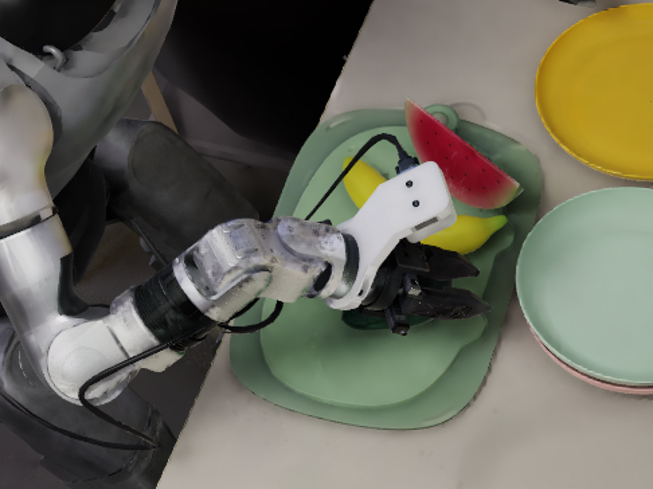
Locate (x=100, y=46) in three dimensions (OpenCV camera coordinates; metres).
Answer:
(-0.174, -0.152, 2.121)

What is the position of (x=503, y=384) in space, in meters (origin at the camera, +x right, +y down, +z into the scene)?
(0.142, 0.113, 2.216)

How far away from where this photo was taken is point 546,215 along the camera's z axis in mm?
2258

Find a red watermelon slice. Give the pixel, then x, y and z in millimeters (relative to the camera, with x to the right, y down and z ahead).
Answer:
(474, 191), at (124, -44, 2302)

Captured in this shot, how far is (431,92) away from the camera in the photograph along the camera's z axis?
241.1cm

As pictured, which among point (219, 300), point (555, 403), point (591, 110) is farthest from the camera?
point (591, 110)

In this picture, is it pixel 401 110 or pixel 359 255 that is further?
pixel 401 110

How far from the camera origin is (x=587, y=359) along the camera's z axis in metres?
2.21

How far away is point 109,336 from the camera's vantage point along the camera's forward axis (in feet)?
6.75

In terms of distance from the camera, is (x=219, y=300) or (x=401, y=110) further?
(x=401, y=110)

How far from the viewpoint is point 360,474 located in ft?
7.13

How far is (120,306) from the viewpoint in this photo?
81.18 inches

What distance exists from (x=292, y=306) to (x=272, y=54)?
43.1 cm

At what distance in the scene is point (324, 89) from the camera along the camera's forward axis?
2.68 m

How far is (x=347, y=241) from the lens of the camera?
82.40 inches

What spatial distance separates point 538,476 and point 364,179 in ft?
1.01

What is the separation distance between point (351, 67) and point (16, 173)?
0.47m

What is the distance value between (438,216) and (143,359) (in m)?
0.24
